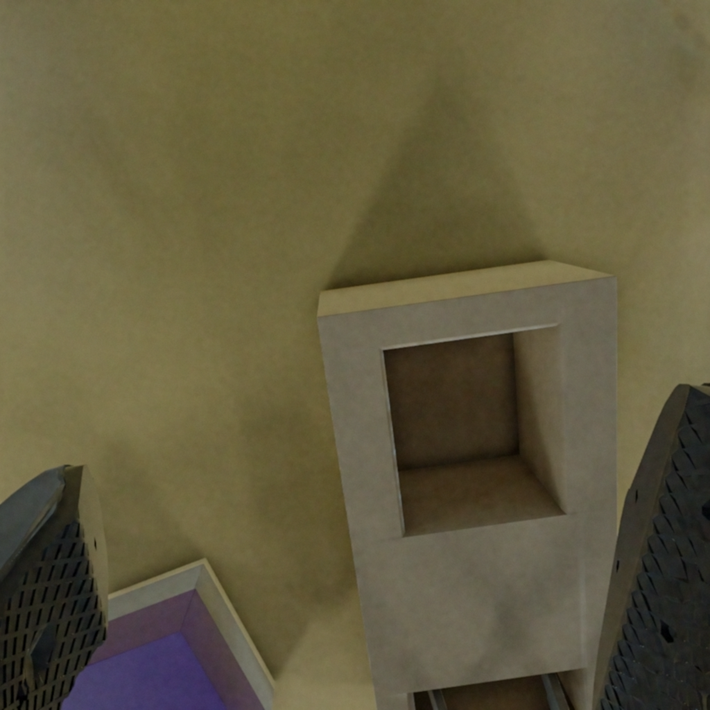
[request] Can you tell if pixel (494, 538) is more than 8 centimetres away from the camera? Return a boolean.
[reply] true
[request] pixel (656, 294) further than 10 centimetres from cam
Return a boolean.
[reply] true
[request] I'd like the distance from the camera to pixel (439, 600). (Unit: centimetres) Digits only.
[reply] 14.6
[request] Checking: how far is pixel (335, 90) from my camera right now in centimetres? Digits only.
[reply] 14.9
